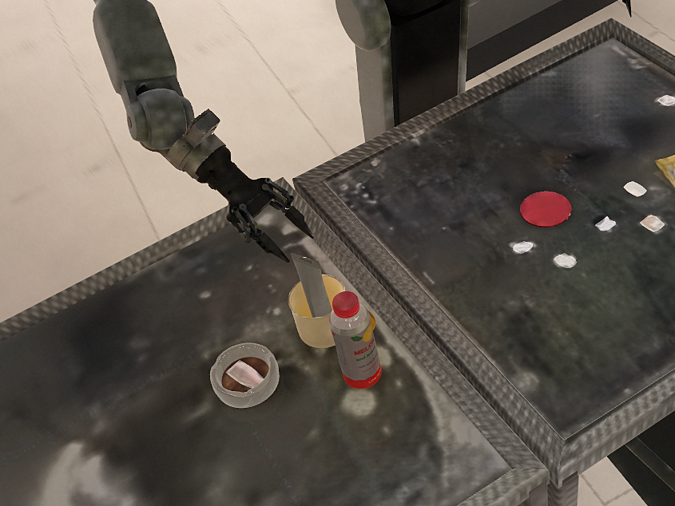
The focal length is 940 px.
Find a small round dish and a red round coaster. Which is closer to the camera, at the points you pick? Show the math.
Small round dish: at (250, 397), depth ~ 143.0 cm
Red round coaster: at (533, 208), depth ~ 168.1 cm
Compare the depths: 143.0 < 168.1
Answer: small round dish
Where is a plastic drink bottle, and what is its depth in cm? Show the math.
Location: (360, 369)
Opposite edges: (337, 351), (375, 342)
Size in the image = sqrt((375 - 337)**2 + (351 - 342)**2) = 39 px
Actual size ~ 5.8 cm
Distance from the camera = focal length * actual size / size in the image = 940 * 5.8 / 39 = 139.8 cm
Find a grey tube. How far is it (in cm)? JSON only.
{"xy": [312, 274], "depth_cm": 144.1}
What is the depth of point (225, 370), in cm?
148.9
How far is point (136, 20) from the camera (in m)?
1.51
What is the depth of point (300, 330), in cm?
149.7
